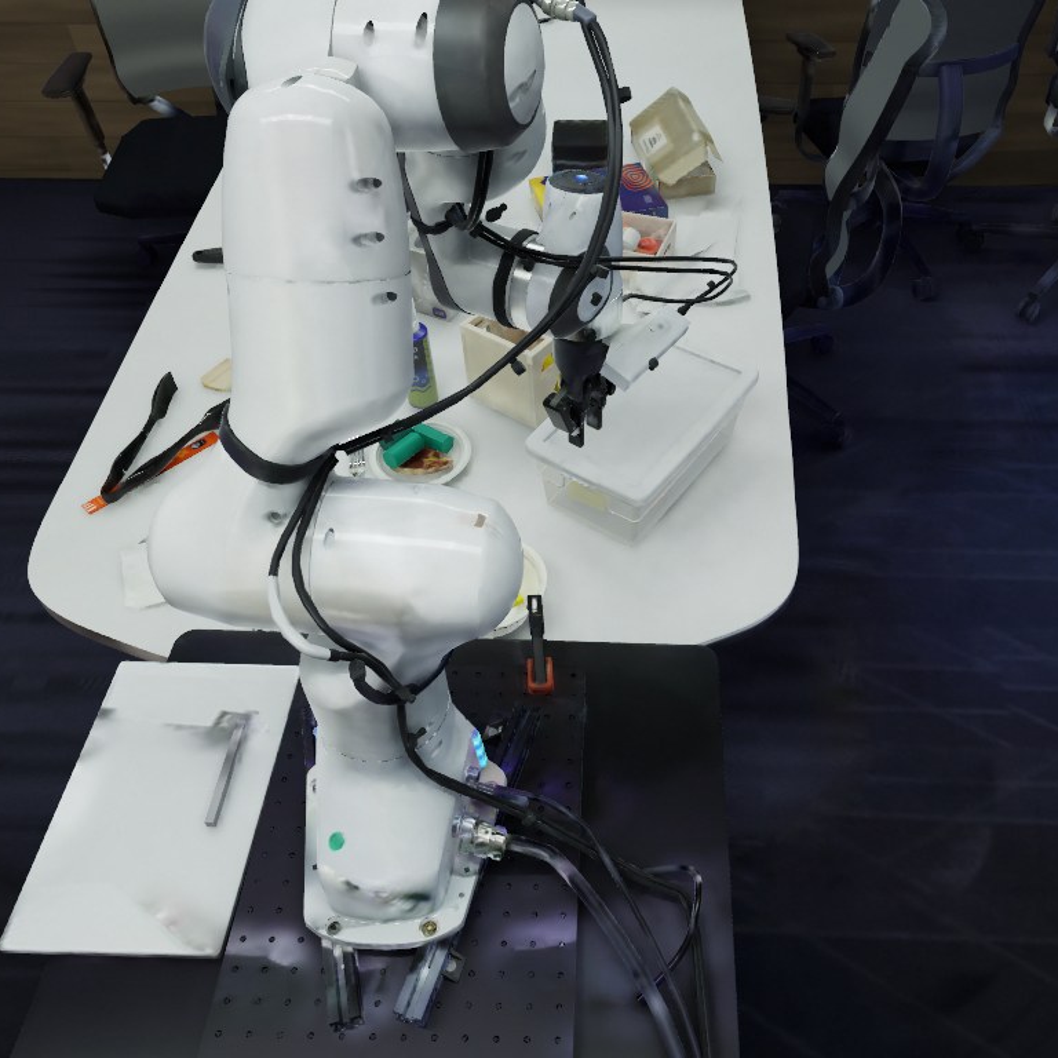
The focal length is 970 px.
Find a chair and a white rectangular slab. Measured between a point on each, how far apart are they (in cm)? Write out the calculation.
Chair: pixel (929, 26), depth ≈ 200.2 cm
White rectangular slab: pixel (138, 798), depth ≈ 94.3 cm
Difference in the image plane ≈ 171.7 cm
Depth difference = 200.2 − 94.3 = 105.9 cm
Total distance = √(difference in the image plane² + depth difference²) = √(171.7² + 105.9²) = 201.7 cm
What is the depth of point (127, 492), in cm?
142.7
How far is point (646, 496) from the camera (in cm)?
126.2
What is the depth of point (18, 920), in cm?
86.5
